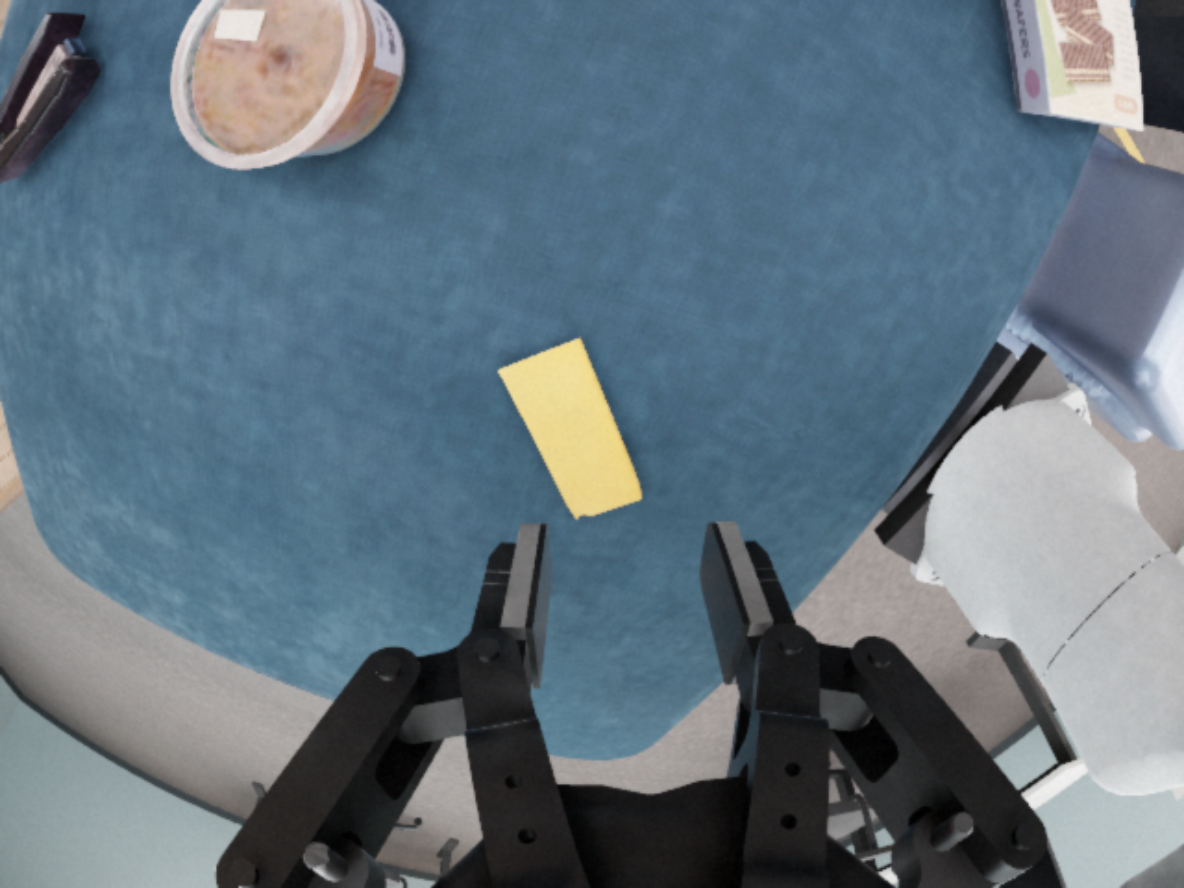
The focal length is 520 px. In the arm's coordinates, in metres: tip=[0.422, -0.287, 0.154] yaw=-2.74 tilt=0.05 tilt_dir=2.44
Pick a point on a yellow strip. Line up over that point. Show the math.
Yellow strip: pixel (578, 411)
Spot straight below the gripper: (604, 353)
Gap right in the picture ≈ -0.014 m
Gap up in the picture ≈ -0.031 m
Picture right, in the arm's axes = (cos(yaw), sin(yaw)) = (cos(-2.74), sin(-2.74)) = (-0.920, -0.391)
Picture up, in the arm's axes = (-sin(yaw), cos(yaw)) = (0.391, -0.920)
Move = gap right × picture right + gap up × picture up = -0.014 × (-0.920, -0.391) + (-0.031) × (0.391, -0.920) = (0.001, 0.034) m
Goal = tip + move = (0.422, -0.287) + (0.001, 0.034) = (0.423, -0.253) m
Length of the move = √(0.001² + 0.034²) = 0.034 m
Lined up already (within 0.02 m)? 0.034 ≥ 0.02, so no
